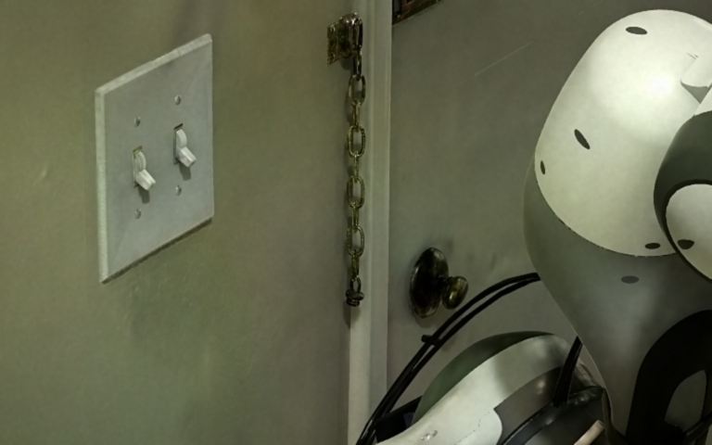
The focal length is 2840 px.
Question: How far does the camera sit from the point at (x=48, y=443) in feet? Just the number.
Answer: 5.7

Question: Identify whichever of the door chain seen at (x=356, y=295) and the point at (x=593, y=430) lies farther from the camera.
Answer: door chain seen at (x=356, y=295)

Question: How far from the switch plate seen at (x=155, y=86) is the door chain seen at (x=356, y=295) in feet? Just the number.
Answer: 1.0

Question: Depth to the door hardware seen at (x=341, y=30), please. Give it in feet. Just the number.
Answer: 6.4

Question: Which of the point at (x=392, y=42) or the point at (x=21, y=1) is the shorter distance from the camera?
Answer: point at (x=21, y=1)

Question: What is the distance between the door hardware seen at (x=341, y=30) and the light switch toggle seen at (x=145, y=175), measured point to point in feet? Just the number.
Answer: 0.8

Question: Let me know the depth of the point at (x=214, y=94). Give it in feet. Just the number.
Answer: 6.0

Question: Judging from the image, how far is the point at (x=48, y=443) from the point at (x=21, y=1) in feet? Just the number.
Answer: 0.9

